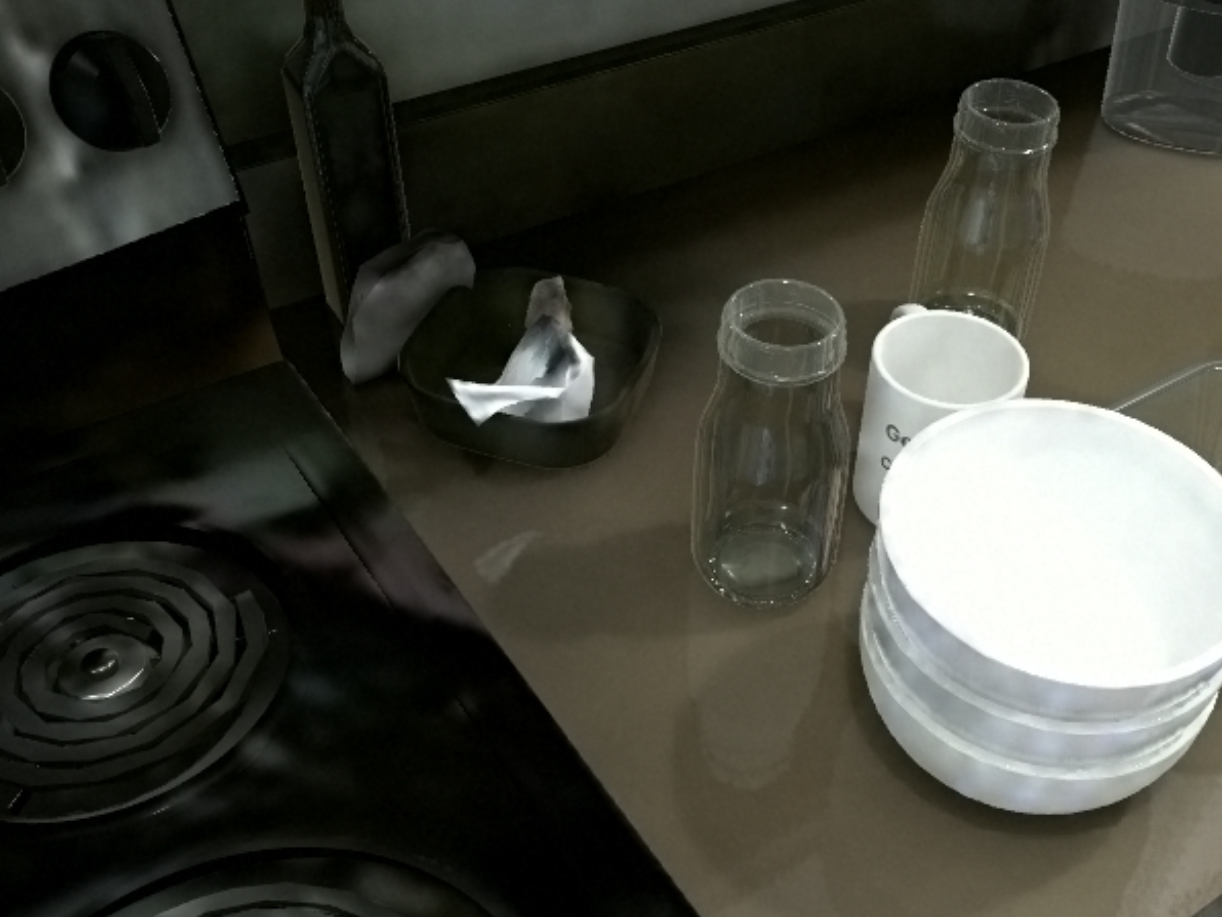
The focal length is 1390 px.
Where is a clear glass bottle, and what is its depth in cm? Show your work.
Position in the image: (993, 230)
Endpoints: (933, 191), (1049, 219)
Span in the image = √((1049 - 933)² + (219 - 191)²) = 119 px
True span ≈ 6.9 cm
Depth = focal length × true span / span in the image = 1390 × 6.9 / 119 = 80.6 cm
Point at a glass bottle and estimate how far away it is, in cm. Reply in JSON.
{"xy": [767, 372], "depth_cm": 61.3}
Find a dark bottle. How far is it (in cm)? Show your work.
Position in the image: (345, 191)
Endpoints: (287, 101), (387, 82)
Span in the image = √((387 - 287)² + (101 - 82)²) = 102 px
True span ≈ 5.6 cm
Depth = focal length × true span / span in the image = 1390 × 5.6 / 102 = 76.3 cm
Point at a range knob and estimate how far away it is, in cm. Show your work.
Position in the image: (111, 91)
Endpoints: (110, 31), (110, 151)
Span in the image = 151 - 31 = 120 px
True span ≈ 5.6 cm
Depth = focal length × true span / span in the image = 1390 × 5.6 / 120 = 64.9 cm
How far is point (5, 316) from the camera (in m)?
0.719
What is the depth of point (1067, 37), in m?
1.167
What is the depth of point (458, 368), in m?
0.833
